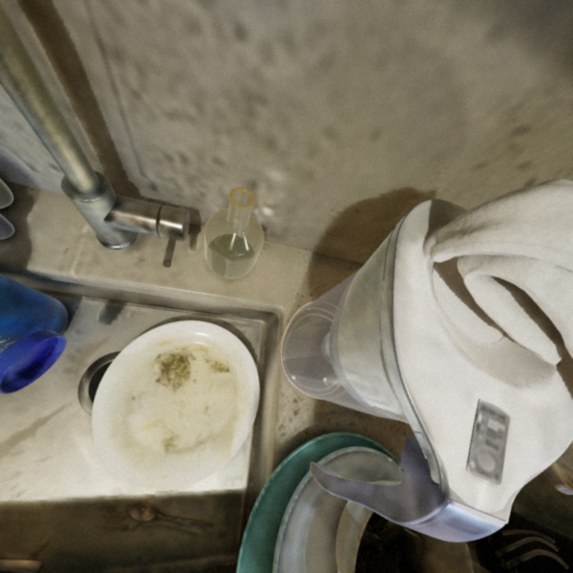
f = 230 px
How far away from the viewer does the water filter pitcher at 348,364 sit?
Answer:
17.6 centimeters
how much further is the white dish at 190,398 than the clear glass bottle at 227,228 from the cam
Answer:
13.9 centimeters
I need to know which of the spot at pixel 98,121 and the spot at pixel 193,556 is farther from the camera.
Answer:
the spot at pixel 193,556
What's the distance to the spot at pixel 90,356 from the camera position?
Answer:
41.5 centimeters
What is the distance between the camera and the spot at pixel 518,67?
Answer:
17.6 centimeters
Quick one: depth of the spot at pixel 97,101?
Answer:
21.8 centimeters
